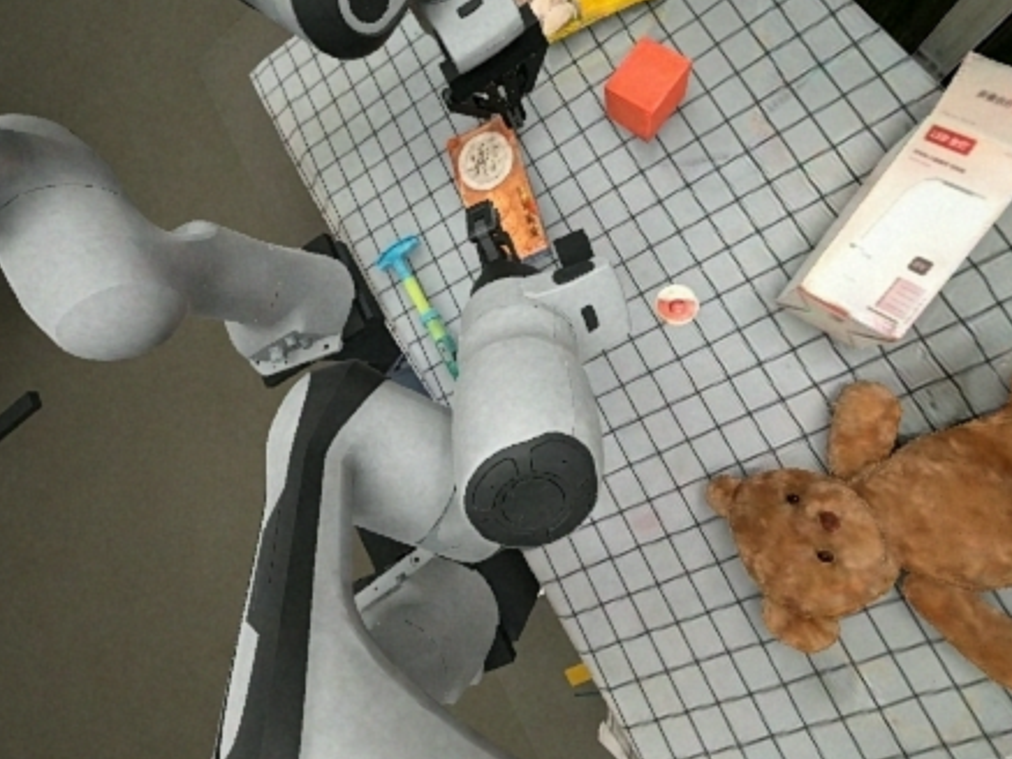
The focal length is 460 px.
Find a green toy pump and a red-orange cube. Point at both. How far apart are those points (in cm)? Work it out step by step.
Green toy pump: pixel (401, 246), depth ≈ 67.6 cm
Red-orange cube: pixel (640, 89), depth ≈ 54.5 cm
Gap across the image ≈ 34.1 cm
Depth gap = 67.6 - 54.5 = 13.1 cm
Straight-line distance = sqrt(gap across the image^2 + depth gap^2) = sqrt(34.1^2 + 13.1^2) = 36.5 cm
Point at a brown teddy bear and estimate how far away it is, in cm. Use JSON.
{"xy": [885, 510], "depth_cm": 45.1}
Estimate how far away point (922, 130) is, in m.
0.445
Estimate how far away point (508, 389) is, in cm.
24.2
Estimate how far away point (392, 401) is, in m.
0.291
